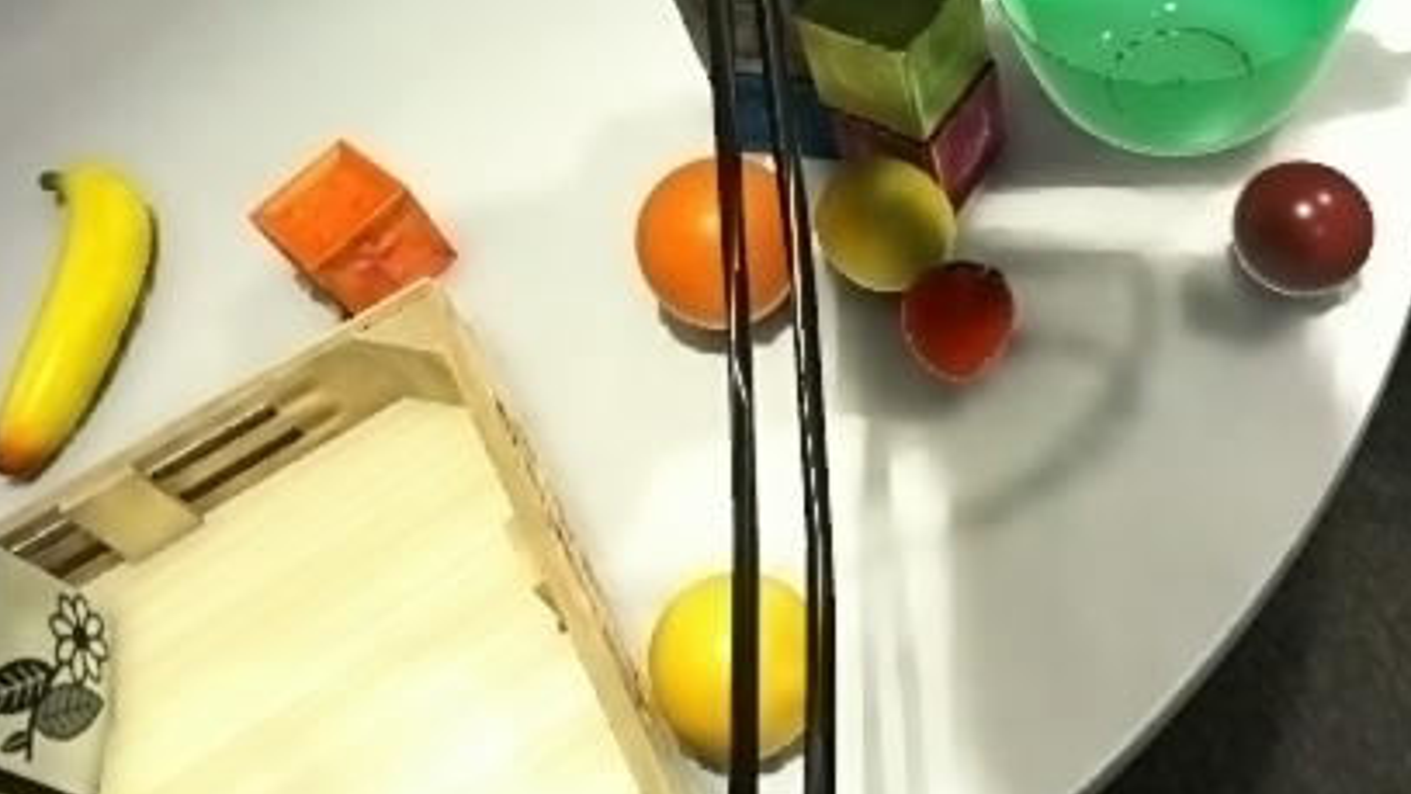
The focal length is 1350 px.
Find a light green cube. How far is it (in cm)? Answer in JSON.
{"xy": [899, 39], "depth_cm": 52.2}
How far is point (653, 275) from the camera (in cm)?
54.2
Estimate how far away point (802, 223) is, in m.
0.252
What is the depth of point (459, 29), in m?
0.740
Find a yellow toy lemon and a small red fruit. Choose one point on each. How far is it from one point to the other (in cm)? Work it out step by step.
Yellow toy lemon: at (868, 206), depth ≈ 54.1 cm
Small red fruit: at (937, 303), depth ≈ 51.8 cm
Gap in the image plane ≈ 4.6 cm
Depth gap = 54.1 - 51.8 = 2.3 cm
Total distance = √(gap in the image plane² + depth gap²) = √(4.6² + 2.3²) = 5.1 cm
